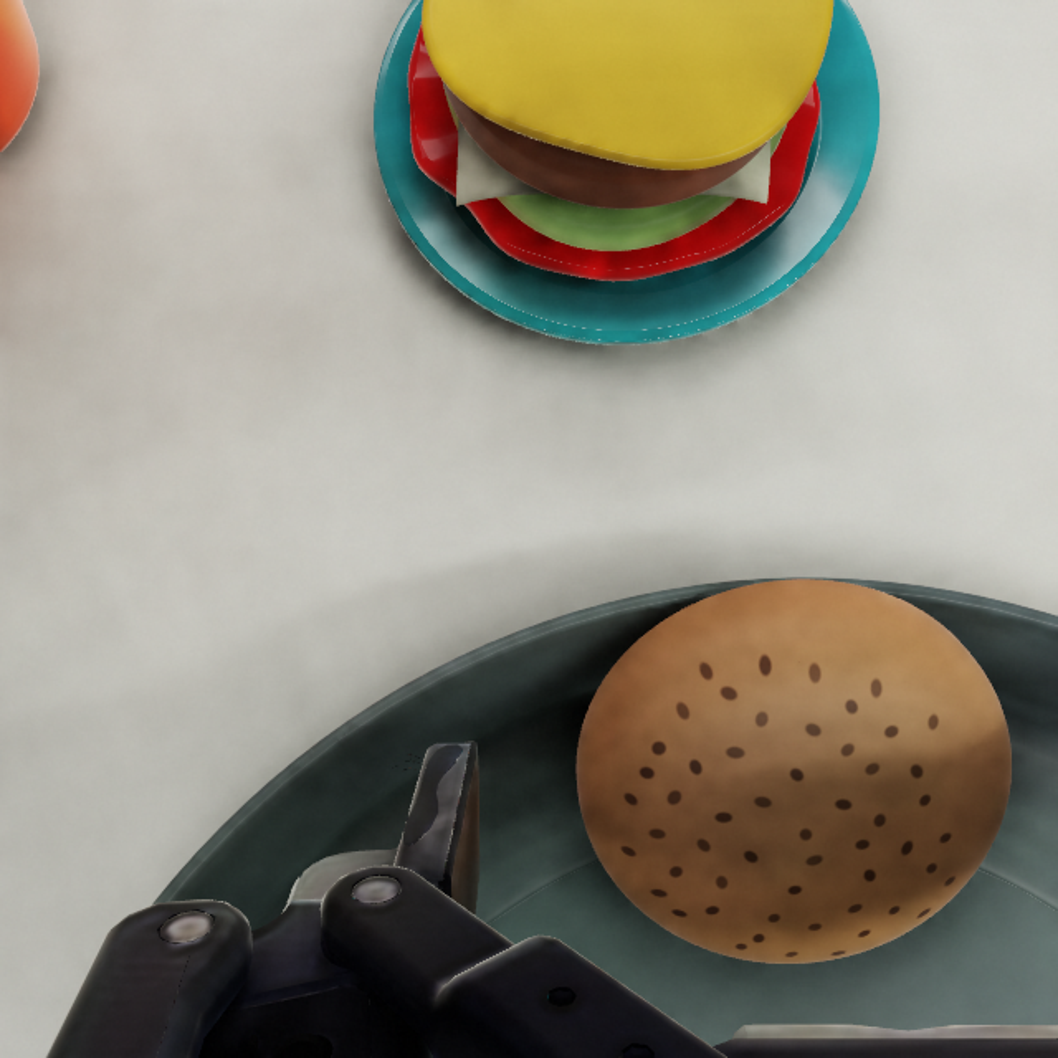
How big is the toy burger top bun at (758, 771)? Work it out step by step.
Actual span ~ 6.4 cm
Edges: (577, 771), (1011, 771)
Span in the image = 1011 - 577 = 434 px
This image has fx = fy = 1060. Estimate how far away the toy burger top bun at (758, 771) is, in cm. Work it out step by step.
Distance = focal length * actual span / span in the image = 1060 * 6.4 / 434 = 15.6 cm
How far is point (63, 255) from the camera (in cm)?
22.1
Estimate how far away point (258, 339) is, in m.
0.216
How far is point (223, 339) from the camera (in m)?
0.216
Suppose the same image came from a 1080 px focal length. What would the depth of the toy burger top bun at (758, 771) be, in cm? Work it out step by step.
Distance = focal length * actual span / span in the image = 1080 * 6.4 / 434 = 15.9 cm
